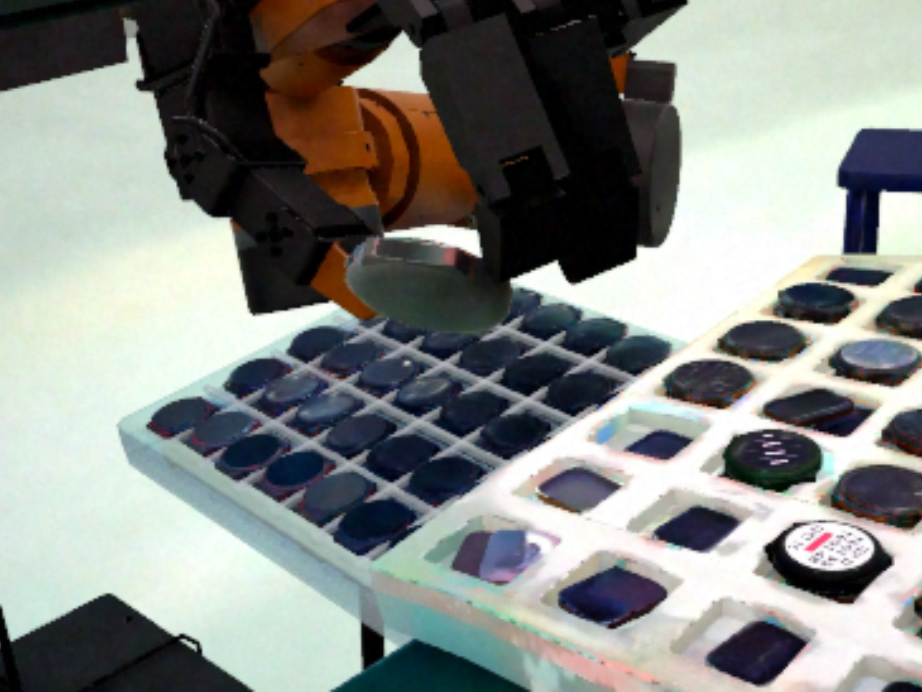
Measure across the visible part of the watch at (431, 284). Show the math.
Real span ≈ 5.3 cm
Edges: (346, 273), (512, 296)
Span in the image = √((512 − 346)² + (296 − 273)²) = 168 px
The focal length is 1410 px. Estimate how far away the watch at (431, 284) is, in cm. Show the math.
Distance = focal length × real span ÷ span in the image = 1410 × 5.3 ÷ 168 = 44.5 cm
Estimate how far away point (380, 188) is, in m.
0.77
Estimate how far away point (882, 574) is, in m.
0.69
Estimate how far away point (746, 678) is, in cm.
63.0
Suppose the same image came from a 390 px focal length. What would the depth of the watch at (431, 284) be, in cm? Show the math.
Distance = focal length × real span ÷ span in the image = 390 × 5.3 ÷ 168 = 12.3 cm
